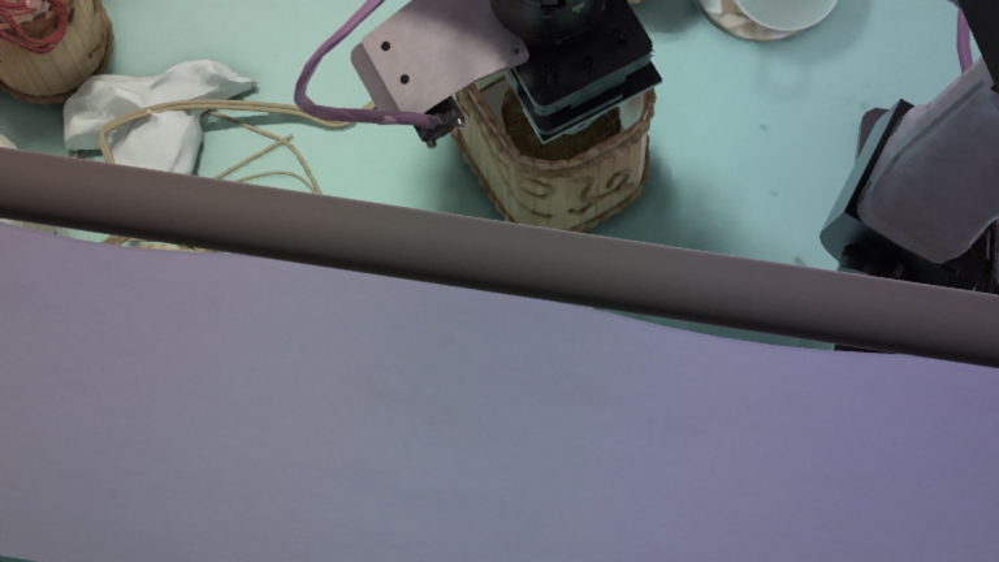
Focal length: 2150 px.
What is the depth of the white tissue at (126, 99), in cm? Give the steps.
Real size ≈ 9.7 cm
Endpoints: (63, 125), (222, 62)
Size in the image = √((222 - 63)² + (125 - 62)²) = 171 px
Distance = focal length × real size / size in the image = 2150 × 9.7 / 171 = 122.0 cm
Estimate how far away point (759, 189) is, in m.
1.229
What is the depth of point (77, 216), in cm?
53.5
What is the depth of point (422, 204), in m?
1.229
